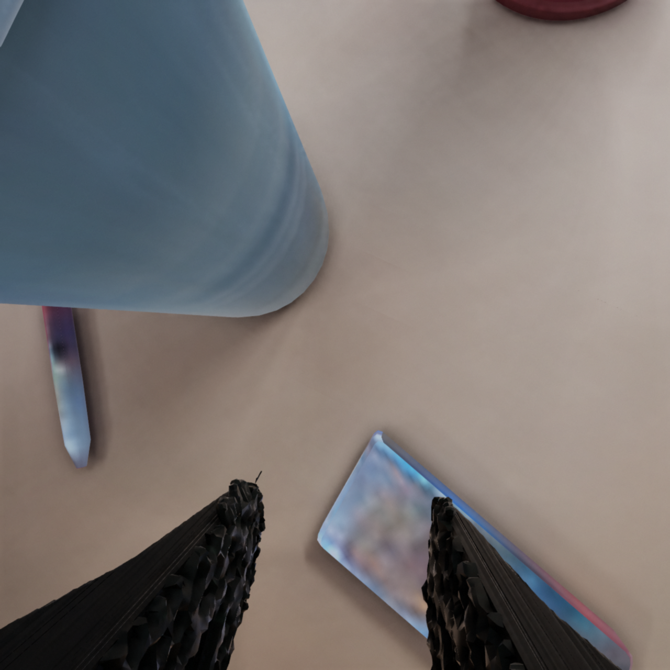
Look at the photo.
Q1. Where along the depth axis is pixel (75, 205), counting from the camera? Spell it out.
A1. Sixty millimetres.

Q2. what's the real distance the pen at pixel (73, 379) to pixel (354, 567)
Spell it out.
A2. One hundred forty-eight millimetres.

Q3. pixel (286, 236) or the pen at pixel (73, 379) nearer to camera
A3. Pixel (286, 236).

